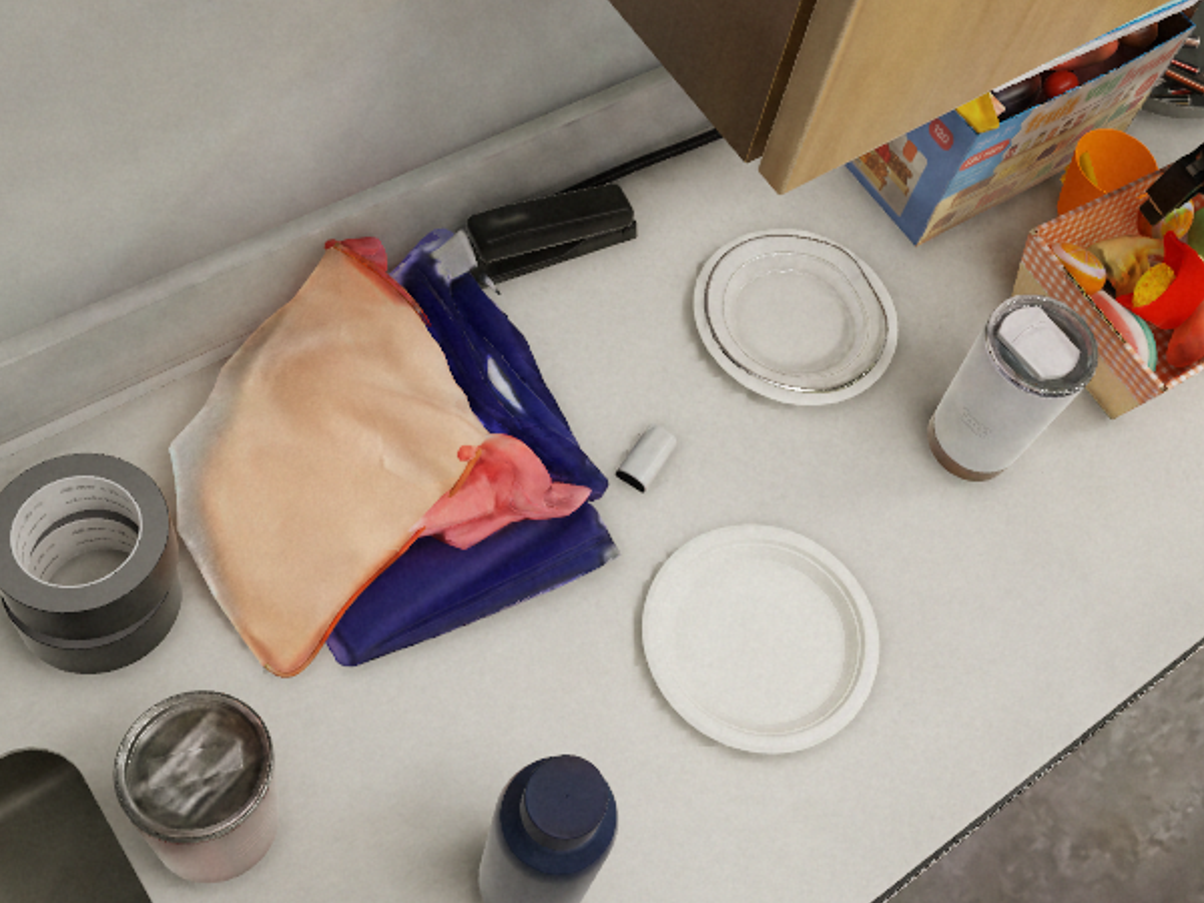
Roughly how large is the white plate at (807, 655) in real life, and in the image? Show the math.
Physical span ≈ 17.9 cm
Edges: (674, 552), (845, 724)
Span in pixels = √((845 - 674)² + (724 - 552)²) = 243 px
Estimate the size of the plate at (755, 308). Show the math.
Physical span ≈ 16.1 cm
Edges: (704, 314), (886, 314)
Span in pixels = 886 - 704 = 182 px
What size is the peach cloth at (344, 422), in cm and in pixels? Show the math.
Physical span ≈ 24.6 cm
Edges: (207, 583), (430, 323)
Span in pixels = √((430 - 207)² + (583 - 323)²) = 343 px
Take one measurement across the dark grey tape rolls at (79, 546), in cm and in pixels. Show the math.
Physical span ≈ 12.2 cm
Edges: (50, 459), (109, 635)
Span in pixels = √((109 - 50)² + (635 - 459)²) = 186 px
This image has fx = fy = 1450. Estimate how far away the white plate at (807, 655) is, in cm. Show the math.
Distance from the camera = focal length · physical span / span in pixels = 1450 · 17.9 / 243 = 106.8 cm
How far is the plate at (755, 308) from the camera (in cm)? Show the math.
Distance from the camera = focal length · physical span / span in pixels = 1450 · 16.1 / 182 = 128.3 cm
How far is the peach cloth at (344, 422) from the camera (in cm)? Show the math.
Distance from the camera = focal length · physical span / span in pixels = 1450 · 24.6 / 343 = 104.0 cm
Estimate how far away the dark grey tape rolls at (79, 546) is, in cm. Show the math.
Distance from the camera = focal length · physical span / span in pixels = 1450 · 12.2 / 186 = 95.1 cm
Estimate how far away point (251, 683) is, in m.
1.00
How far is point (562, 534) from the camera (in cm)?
108.5
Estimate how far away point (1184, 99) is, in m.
1.46
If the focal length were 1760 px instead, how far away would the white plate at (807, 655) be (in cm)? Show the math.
Distance from the camera = focal length · physical span / span in pixels = 1760 · 17.9 / 243 = 129.6 cm
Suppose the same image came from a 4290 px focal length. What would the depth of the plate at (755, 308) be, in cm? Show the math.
Distance from the camera = focal length · physical span / span in pixels = 4290 · 16.1 / 182 = 379.5 cm
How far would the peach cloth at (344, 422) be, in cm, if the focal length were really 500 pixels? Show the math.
Distance from the camera = focal length · physical span / span in pixels = 500 · 24.6 / 343 = 35.9 cm
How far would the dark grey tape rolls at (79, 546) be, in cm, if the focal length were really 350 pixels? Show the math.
Distance from the camera = focal length · physical span / span in pixels = 350 · 12.2 / 186 = 23.0 cm
